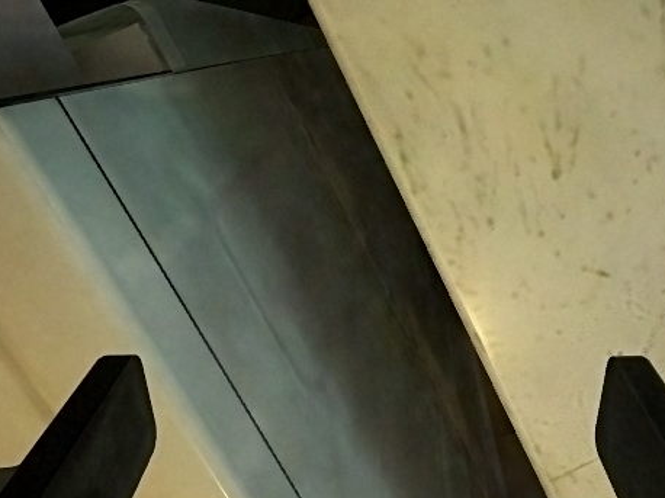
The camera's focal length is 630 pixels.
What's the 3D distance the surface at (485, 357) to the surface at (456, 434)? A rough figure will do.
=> 43 centimetres
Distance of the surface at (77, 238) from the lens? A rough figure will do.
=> 21 centimetres
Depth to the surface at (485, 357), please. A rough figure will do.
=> 30 centimetres
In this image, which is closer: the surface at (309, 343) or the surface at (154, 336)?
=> the surface at (154, 336)
